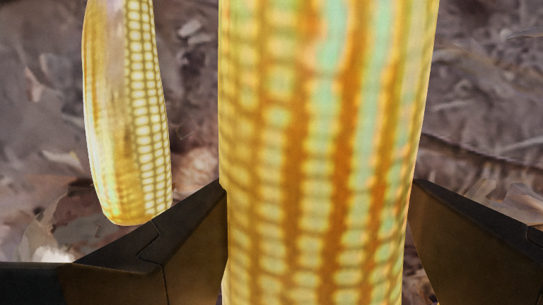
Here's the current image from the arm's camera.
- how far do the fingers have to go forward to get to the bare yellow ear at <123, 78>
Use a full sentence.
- The axial distance from the jaws to the bare yellow ear at <123, 78> is 14.2 cm.
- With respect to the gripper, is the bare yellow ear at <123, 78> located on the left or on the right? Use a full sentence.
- The bare yellow ear at <123, 78> lies to the gripper's left.
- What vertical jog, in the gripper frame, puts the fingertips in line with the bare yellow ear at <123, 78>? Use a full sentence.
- In the eye-in-hand camera, the up/down gap between the gripper's aim and the bare yellow ear at <123, 78> is 0.3 cm up.
